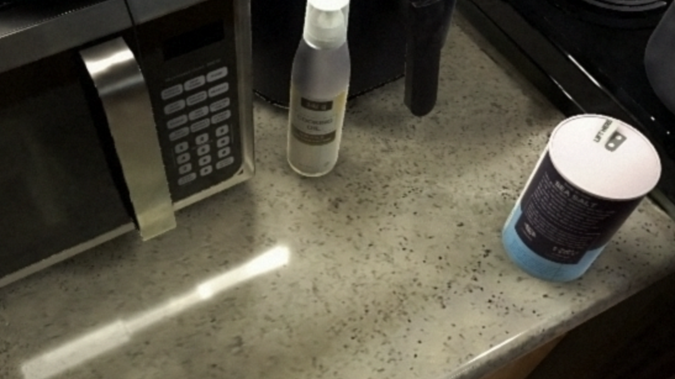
Question: What is the depth value of the blue salt canister at (554, 222)? A rough figure will do.
Answer: Roughly 56 centimeters from the viewpoint.

Question: The blue salt canister at (554, 222) — how wide is it in reality? A rough figure will do.
Answer: My estimate is 8 centimeters.

Question: Check the length of the blue salt canister at (554, 222). A rough figure will do.
Answer: Roughly 16 centimeters.

